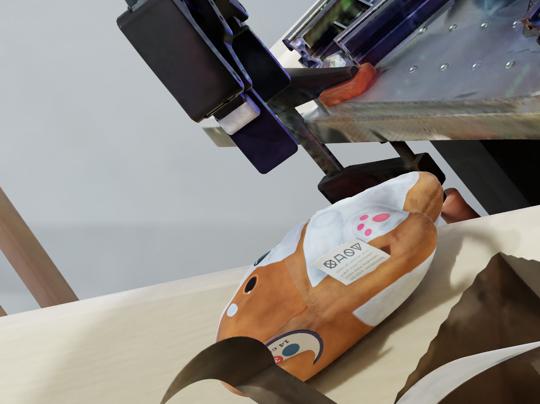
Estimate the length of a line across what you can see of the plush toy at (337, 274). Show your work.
True size ≈ 6.3 cm
Endpoints: (296, 225), (378, 323)
Size in pixels = √((378 - 296)² + (323 - 225)²) = 128 px
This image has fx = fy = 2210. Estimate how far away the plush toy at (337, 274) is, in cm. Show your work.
Distance from the camera = focal length · true size / size in pixels = 2210 · 6.3 / 128 = 108.8 cm
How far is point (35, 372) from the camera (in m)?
1.368
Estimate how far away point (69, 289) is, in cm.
177.6
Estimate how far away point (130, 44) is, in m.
2.497
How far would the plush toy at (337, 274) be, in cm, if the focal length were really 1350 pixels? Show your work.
Distance from the camera = focal length · true size / size in pixels = 1350 · 6.3 / 128 = 66.4 cm
